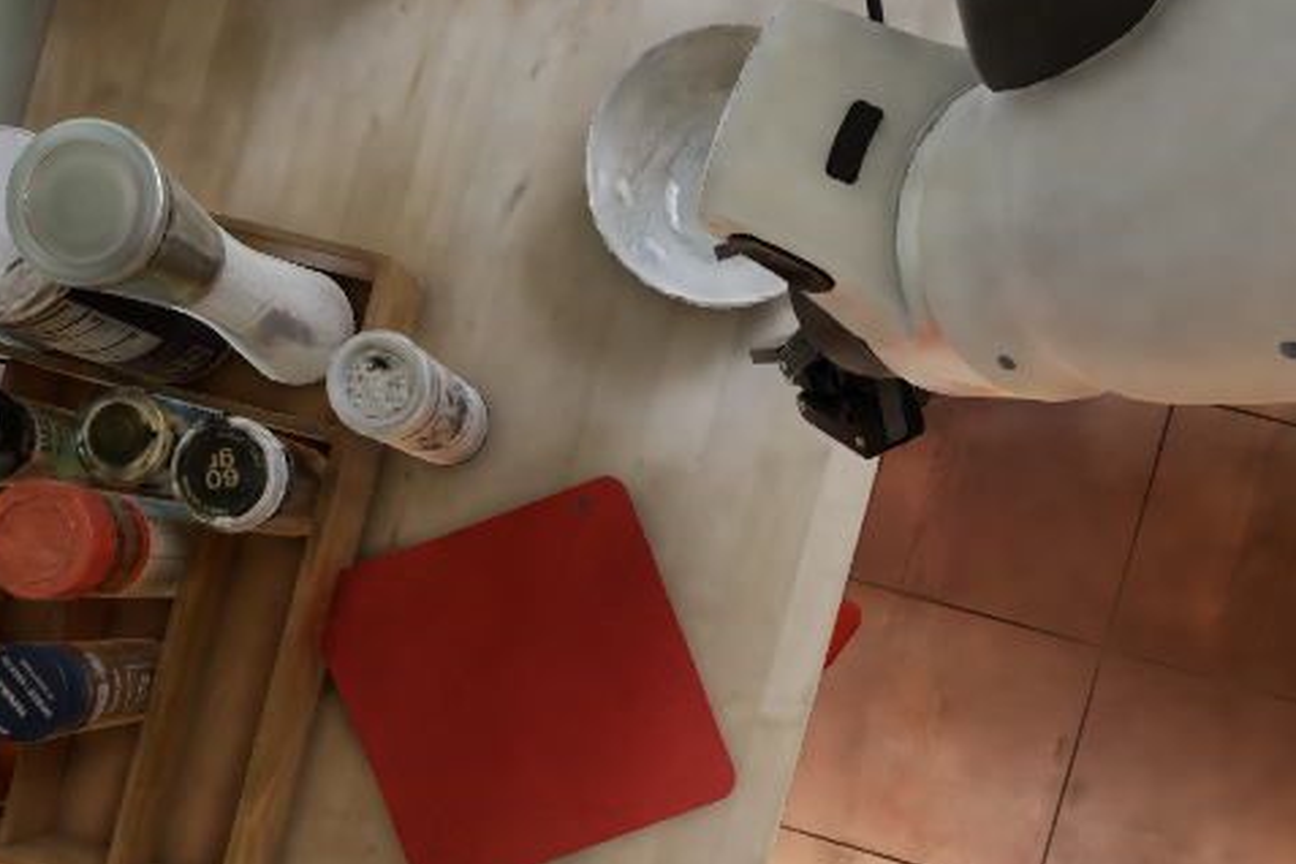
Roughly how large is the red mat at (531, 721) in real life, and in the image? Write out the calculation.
True size ≈ 18.9 cm
Edge pixels: (462, 527), (578, 850)
Size in the image = sqrt((578 - 462)^2 + (850 - 527)^2) = 343 px
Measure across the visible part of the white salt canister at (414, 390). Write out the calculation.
True size ≈ 4.7 cm
Edge pixels: (378, 439), (436, 361)
Size in the image = sqrt((436 - 378)^2 + (439 - 361)^2) = 97 px
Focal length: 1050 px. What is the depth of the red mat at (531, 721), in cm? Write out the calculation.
Distance = focal length * true size / size in the image = 1050 * 18.9 / 343 = 57.9 cm
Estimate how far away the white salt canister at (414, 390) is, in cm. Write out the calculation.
Distance = focal length * true size / size in the image = 1050 * 4.7 / 97 = 50.9 cm
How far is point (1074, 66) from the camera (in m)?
0.209
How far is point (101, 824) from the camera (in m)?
0.592
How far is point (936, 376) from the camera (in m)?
0.302
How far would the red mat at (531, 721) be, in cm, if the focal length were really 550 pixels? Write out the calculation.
Distance = focal length * true size / size in the image = 550 * 18.9 / 343 = 30.3 cm
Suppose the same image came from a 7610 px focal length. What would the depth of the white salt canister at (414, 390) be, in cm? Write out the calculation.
Distance = focal length * true size / size in the image = 7610 * 4.7 / 97 = 368.7 cm
